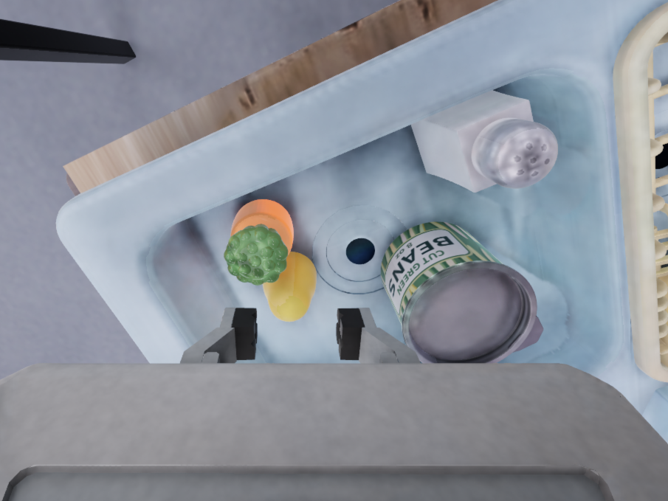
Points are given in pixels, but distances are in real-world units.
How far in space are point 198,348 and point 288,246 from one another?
7.9cm

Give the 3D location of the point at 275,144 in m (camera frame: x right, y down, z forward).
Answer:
(-0.025, -0.044, 0.153)

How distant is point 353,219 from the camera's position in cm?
23.2

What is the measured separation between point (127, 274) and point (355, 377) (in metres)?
0.116

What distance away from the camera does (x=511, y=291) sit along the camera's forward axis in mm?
201

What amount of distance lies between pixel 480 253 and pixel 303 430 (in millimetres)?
133

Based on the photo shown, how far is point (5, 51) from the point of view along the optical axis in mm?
406

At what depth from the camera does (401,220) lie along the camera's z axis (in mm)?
235

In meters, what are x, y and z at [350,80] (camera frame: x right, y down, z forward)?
(0.005, -0.066, 0.147)

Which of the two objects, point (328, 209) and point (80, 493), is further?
point (328, 209)

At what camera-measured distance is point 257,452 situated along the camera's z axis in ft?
0.326

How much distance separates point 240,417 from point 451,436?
5.8cm

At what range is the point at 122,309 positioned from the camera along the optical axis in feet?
0.581

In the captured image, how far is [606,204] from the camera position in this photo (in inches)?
7.43

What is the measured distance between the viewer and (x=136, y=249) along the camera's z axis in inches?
6.49

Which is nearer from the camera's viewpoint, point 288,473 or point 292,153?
point 288,473

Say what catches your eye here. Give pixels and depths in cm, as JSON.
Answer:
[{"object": "orange toy vegetable", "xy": [261, 227], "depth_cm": 18.3}]

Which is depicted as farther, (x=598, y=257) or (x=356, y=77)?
(x=598, y=257)
